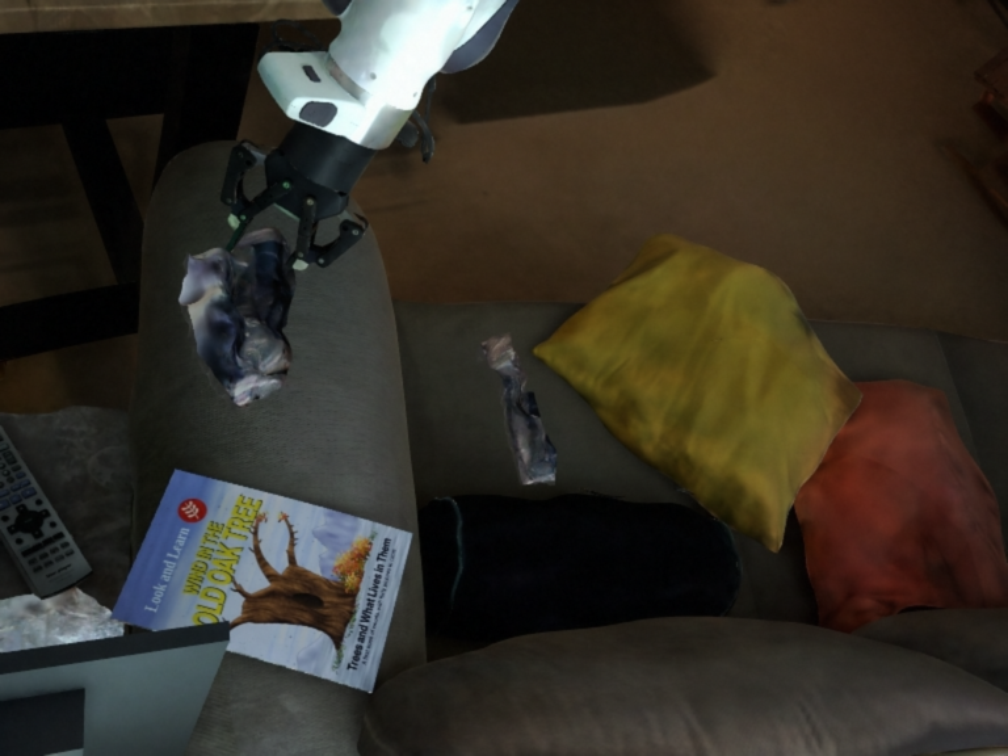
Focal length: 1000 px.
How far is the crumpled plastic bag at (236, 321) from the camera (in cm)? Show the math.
True span ≈ 9.6 cm
Opposite edges: (189, 332), (288, 310)
Span in the image = √((288 - 189)² + (332 - 310)²) = 101 px
Distance = focal length × true span / span in the image = 1000 × 9.6 / 101 = 95.0 cm
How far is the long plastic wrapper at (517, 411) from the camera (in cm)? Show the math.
True span ≈ 21.5 cm
Opposite edges: (491, 337), (543, 482)
Span in the image = √((543 - 491)² + (482 - 337)²) = 154 px
Distance = focal length × true span / span in the image = 1000 × 21.5 / 154 = 139.6 cm
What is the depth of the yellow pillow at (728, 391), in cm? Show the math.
True span ≈ 39.9 cm
Opposite edges: (618, 276), (810, 475)
Span in the image = √((810 - 618)² + (475 - 276)²) = 277 px
Distance = focal length × true span / span in the image = 1000 × 39.9 / 277 = 144.0 cm
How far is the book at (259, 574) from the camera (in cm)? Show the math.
True span ≈ 22.3 cm
Opposite edges: (143, 542), (392, 612)
Span in the image = √((392 - 143)² + (612 - 542)²) = 259 px
Distance = focal length × true span / span in the image = 1000 × 22.3 / 259 = 86.1 cm
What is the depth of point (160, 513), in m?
0.876
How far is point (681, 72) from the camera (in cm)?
265.5
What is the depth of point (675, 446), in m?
1.367
